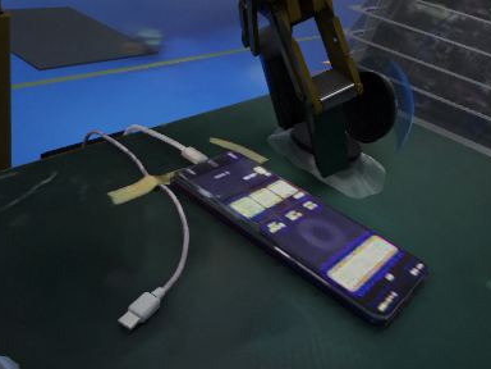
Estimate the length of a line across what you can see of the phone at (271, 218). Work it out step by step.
Real size ≈ 15.5 cm
Opposite edges: (184, 167), (407, 299)
Apparent size = √((407 - 184)² + (299 - 167)²) = 259 px
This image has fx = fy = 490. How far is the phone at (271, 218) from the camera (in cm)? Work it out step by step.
Depth = focal length × real size / apparent size = 490 × 15.5 / 259 = 29.3 cm
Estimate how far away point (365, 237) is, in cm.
30.1
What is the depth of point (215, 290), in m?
0.249
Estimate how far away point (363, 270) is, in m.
0.272
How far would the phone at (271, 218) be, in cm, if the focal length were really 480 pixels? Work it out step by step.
Depth = focal length × real size / apparent size = 480 × 15.5 / 259 = 28.7 cm
